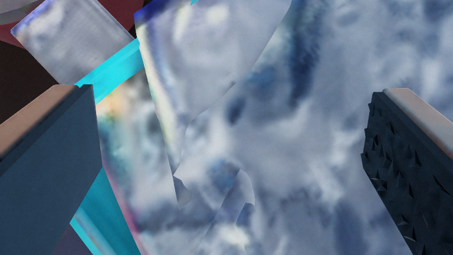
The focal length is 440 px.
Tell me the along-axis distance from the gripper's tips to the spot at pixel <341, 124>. Roughly 3 centimeters.
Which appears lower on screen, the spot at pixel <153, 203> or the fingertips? The spot at pixel <153, 203> is lower in the shot.
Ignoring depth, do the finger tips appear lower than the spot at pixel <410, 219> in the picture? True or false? False.
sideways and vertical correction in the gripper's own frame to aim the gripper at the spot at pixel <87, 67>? Left: 6 centimeters; down: 1 centimeter.
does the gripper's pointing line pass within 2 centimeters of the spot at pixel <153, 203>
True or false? False.
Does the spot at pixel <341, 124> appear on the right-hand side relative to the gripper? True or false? True.
